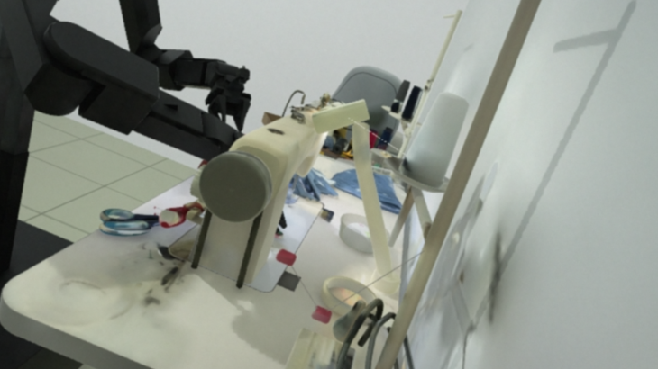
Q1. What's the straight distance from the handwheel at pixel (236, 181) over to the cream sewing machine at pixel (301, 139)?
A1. I get 19.3 cm.

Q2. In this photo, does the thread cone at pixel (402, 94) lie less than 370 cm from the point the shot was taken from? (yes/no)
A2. yes

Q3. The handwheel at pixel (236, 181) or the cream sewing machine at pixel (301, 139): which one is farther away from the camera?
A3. It's the cream sewing machine.

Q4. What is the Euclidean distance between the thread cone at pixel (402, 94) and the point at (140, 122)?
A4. Around 114.7 cm, point to point.

